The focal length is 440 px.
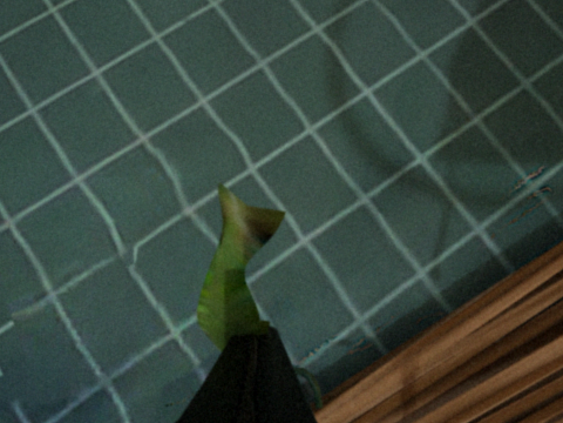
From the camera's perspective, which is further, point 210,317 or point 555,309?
point 555,309

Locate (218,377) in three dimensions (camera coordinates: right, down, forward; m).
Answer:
(-0.010, 0.026, 0.070)

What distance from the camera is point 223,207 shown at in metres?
0.08

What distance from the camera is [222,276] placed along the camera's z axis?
81mm

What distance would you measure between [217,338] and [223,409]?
28 millimetres

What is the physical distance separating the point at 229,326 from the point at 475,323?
151 mm

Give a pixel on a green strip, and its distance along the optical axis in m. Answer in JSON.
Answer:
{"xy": [239, 240], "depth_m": 0.076}

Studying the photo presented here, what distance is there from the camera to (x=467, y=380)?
0.20 m

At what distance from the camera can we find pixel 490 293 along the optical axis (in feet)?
0.67

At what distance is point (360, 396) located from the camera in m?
0.19

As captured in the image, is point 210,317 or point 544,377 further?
point 544,377

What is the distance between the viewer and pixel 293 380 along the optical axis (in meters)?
0.07

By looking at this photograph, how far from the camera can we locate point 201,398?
0.209ft

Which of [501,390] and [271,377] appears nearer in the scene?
[271,377]

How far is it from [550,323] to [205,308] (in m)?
0.19

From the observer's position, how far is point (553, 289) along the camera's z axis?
20.5 centimetres

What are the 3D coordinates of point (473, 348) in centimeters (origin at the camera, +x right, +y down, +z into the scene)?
(8.5, 6.1, 19.8)

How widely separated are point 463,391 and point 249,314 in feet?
0.51
